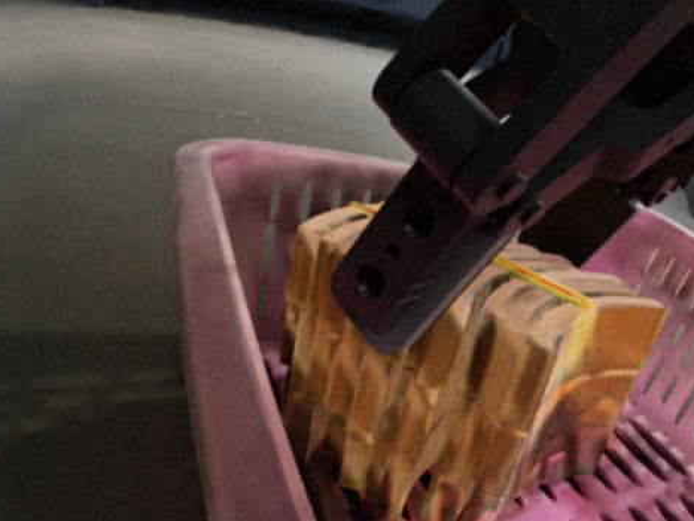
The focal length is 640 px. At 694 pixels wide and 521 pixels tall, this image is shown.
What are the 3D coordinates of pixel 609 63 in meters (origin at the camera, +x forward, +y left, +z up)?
(0.072, -0.031, 0.025)

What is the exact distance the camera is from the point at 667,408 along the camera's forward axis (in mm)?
222

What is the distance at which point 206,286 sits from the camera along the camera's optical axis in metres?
0.12

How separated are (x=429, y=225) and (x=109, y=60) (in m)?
0.94

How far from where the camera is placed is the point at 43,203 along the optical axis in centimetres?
33.0

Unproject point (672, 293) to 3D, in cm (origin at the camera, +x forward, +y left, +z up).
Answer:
(23.3, -12.9, -1.2)

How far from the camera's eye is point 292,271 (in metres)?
0.16

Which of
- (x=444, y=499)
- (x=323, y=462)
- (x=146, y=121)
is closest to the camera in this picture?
(x=444, y=499)

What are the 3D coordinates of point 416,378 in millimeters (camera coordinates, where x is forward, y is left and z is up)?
(143, -16, -27)

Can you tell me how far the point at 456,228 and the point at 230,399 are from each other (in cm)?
4.7

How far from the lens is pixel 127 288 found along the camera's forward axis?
0.847 feet

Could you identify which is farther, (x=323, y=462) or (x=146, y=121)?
(x=146, y=121)

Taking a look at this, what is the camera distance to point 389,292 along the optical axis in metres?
0.12

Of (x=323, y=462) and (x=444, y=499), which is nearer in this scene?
(x=444, y=499)

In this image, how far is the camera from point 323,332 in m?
0.16

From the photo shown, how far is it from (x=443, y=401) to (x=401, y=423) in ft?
0.06

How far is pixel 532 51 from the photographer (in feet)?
0.35

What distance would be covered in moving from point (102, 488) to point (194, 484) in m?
0.03

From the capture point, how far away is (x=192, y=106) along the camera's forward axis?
0.66 m

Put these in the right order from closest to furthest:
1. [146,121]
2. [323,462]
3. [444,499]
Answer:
1. [444,499]
2. [323,462]
3. [146,121]

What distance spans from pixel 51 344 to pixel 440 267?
156 millimetres

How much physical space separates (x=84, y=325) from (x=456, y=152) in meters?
0.18
